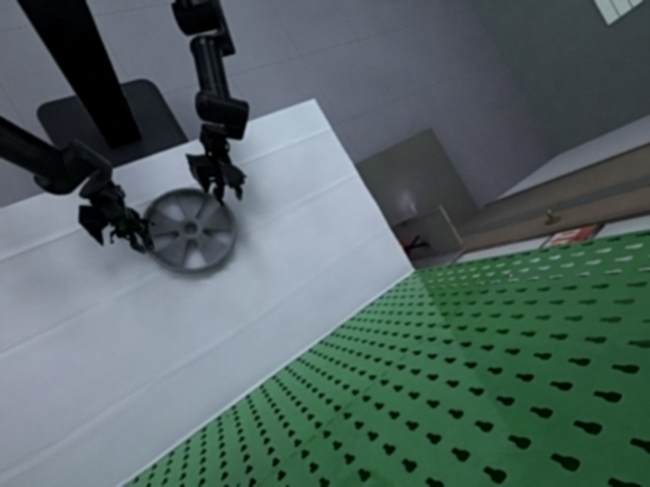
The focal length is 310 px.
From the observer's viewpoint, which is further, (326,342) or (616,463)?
(326,342)

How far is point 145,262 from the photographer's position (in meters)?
0.991

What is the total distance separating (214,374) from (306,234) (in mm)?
578

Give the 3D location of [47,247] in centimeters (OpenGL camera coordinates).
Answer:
(-82.4, -1.1, -91.0)

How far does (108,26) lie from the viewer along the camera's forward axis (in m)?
1.922

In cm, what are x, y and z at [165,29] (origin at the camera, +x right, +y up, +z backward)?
(-106.6, 142.4, -204.5)

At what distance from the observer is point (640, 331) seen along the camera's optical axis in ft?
1.338

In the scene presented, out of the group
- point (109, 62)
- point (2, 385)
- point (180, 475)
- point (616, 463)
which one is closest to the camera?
point (616, 463)

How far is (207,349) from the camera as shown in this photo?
1004 millimetres

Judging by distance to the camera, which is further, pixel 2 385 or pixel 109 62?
pixel 109 62

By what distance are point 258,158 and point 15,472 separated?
114.2 cm

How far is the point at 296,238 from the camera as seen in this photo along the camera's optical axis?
1.182 m

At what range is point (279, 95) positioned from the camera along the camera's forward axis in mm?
2247

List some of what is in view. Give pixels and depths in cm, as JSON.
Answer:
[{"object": "gray spoked wheel", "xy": [219, 219], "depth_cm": 108.0}]

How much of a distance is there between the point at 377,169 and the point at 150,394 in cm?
204.4

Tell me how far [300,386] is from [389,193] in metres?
1.846

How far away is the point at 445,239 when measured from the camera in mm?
1807

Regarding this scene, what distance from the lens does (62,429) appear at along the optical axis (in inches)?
33.20
